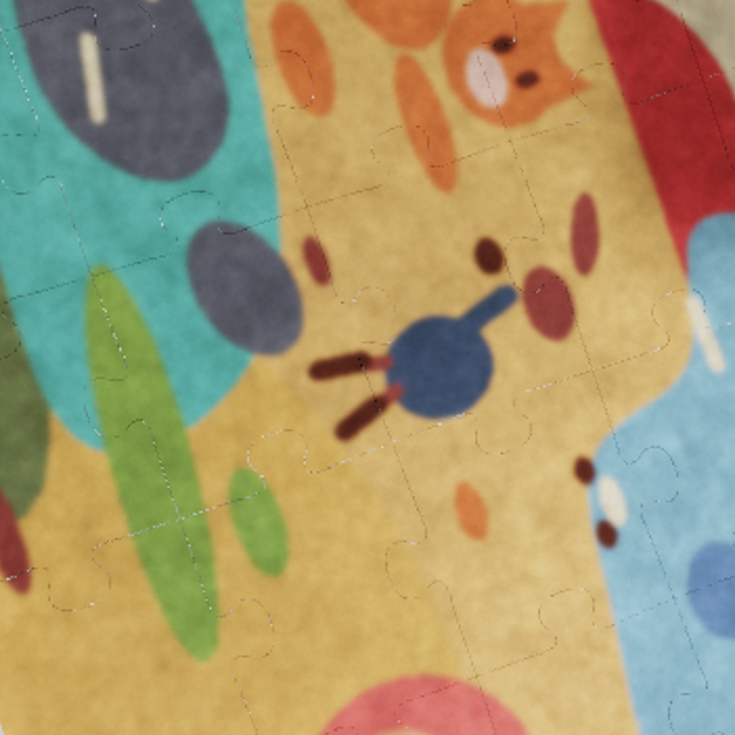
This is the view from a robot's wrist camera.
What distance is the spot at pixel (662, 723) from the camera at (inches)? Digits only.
8.3
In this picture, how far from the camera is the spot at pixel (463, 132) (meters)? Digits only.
0.224
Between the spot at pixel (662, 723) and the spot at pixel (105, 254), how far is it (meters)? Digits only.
0.151
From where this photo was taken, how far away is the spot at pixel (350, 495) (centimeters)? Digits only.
21.0
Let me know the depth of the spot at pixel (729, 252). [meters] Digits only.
0.228
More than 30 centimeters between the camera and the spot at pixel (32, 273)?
no
